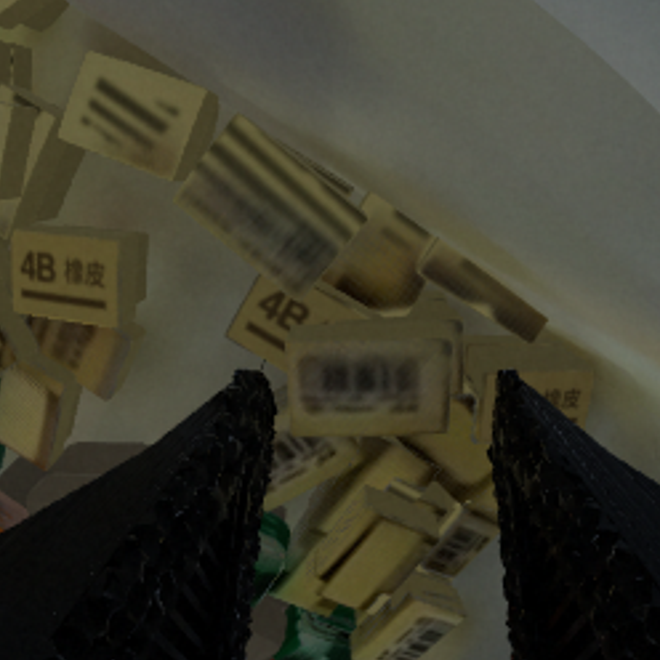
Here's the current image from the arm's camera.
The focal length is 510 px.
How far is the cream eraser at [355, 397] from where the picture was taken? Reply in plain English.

Around 98 millimeters.

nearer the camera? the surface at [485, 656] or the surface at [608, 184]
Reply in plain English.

It looks like the surface at [608, 184] is nearer.

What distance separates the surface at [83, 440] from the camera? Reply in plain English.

Its depth is about 148 millimeters.

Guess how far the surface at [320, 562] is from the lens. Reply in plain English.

I'd estimate 117 millimeters.

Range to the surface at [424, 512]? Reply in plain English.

Close to 119 millimeters.

